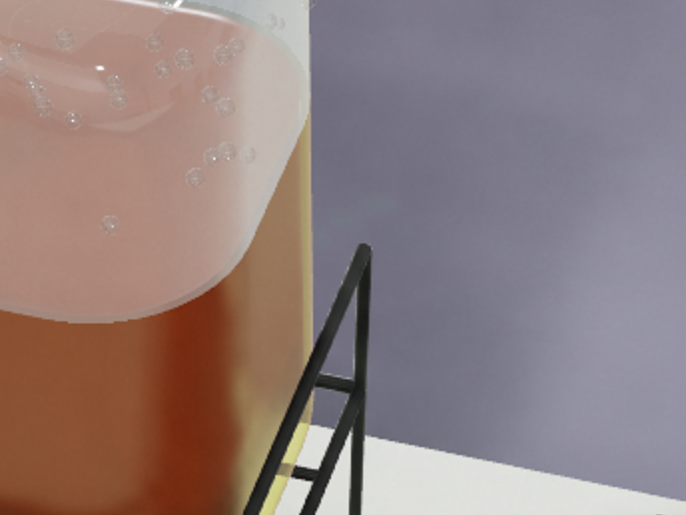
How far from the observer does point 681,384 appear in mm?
2797

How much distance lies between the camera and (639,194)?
292.3 centimetres

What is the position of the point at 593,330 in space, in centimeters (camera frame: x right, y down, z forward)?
(15.3, 4.4, 283.2)

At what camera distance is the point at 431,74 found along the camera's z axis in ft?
9.87

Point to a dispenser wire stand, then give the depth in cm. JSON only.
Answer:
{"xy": [359, 272], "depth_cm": 131.2}

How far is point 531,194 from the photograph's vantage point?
2923 millimetres

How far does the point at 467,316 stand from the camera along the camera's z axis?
284.2 cm

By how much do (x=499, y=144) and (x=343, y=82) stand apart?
0.12m

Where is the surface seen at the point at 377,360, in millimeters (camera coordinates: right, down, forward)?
(21, 62, 2813)

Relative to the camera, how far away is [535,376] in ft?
9.20

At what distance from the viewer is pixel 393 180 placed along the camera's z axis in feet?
9.62

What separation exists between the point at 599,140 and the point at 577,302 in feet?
0.50

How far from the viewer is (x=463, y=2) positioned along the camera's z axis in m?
3.06
